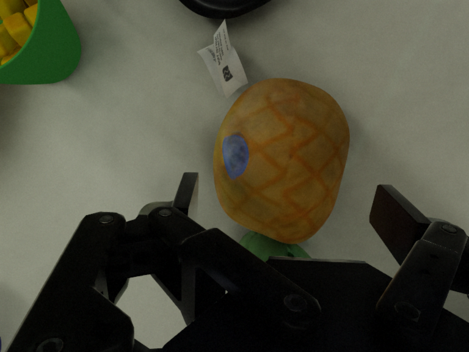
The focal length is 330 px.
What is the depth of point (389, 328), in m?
0.07
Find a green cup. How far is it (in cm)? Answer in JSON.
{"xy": [36, 61], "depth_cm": 17.9}
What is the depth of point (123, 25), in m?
0.24
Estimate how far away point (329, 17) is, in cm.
24.3
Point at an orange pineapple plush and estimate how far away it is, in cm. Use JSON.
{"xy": [301, 136], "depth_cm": 16.4}
